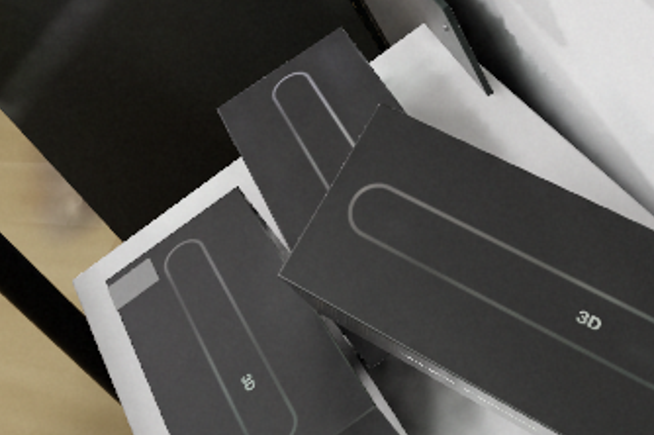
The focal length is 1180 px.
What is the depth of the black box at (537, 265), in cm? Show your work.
Actual size: about 10.9 cm
Edges: (470, 399), (574, 192)
Size in pixels = sqrt((574 - 470)^2 + (399 - 192)^2) = 232 px
Depth = focal length * actual size / size in pixels = 1180 * 10.9 / 232 = 55.4 cm
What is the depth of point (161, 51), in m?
1.313
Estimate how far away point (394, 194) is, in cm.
57.0
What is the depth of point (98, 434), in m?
1.512
